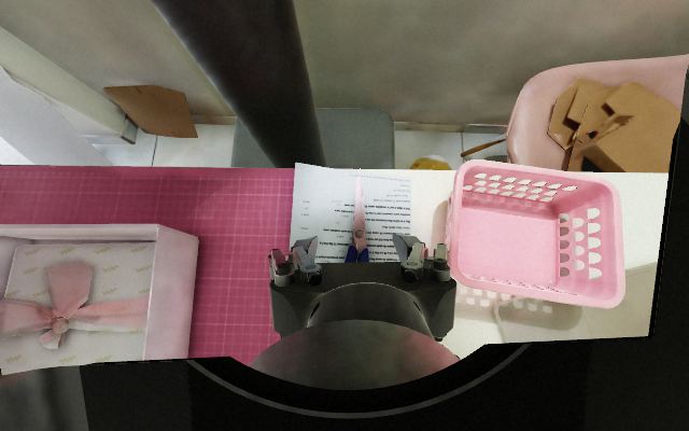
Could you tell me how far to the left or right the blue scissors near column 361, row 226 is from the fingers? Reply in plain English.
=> About 9 millimeters right.
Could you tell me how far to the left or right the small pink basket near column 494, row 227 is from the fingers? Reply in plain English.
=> About 170 millimeters right.
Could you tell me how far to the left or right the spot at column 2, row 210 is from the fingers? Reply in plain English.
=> About 441 millimeters left.
